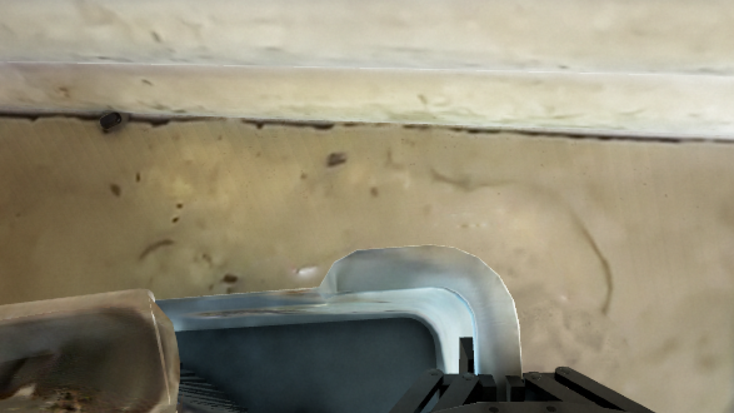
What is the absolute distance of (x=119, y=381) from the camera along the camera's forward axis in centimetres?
18.8

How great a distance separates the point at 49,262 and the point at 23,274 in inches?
0.74

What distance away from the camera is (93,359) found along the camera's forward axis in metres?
0.196

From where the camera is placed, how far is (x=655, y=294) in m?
0.278

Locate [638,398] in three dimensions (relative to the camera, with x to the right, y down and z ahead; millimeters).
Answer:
(137, 97, 269)

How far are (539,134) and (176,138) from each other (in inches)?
8.65

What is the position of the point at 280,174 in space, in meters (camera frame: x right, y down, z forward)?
(-0.052, -0.019, 0.320)

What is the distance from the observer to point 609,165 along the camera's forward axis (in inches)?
11.62

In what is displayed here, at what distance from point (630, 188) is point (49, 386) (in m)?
0.289

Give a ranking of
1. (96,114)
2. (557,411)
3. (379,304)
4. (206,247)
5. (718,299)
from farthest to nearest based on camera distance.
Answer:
1. (96,114)
2. (206,247)
3. (718,299)
4. (379,304)
5. (557,411)

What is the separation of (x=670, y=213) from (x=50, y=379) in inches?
11.82

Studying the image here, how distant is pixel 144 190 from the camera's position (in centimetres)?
32.9

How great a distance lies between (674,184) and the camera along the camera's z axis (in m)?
0.289

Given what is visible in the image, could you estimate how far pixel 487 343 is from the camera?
0.168 metres

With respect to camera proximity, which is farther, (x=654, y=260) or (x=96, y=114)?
(x=96, y=114)

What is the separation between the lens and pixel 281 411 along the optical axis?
0.289m

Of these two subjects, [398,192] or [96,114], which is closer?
[398,192]
